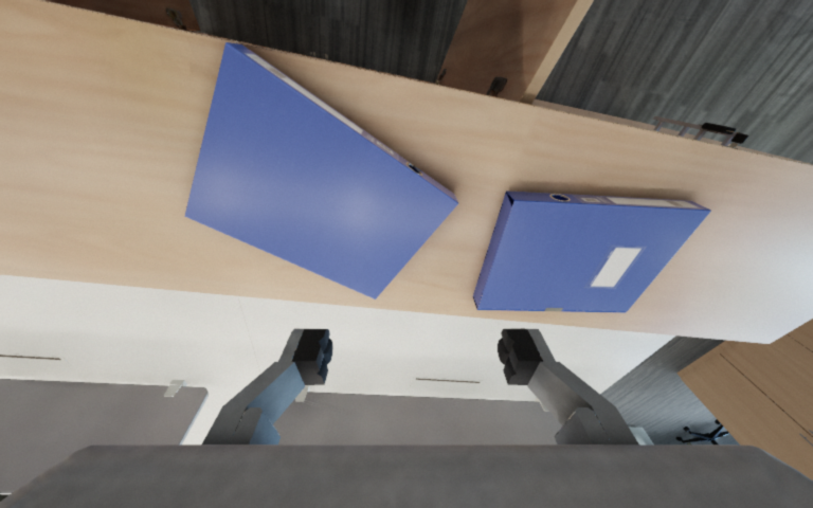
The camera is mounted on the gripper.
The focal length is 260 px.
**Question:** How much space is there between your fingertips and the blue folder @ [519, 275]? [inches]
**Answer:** around 15.5 in

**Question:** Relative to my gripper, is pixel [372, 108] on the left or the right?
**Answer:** left

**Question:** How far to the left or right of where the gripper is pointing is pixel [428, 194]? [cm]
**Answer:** right 2.6 cm

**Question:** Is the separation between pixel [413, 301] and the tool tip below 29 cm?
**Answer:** no

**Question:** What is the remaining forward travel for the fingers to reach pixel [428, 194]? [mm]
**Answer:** around 269 mm

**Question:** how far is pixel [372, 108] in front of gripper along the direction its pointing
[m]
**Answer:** around 0.301 m

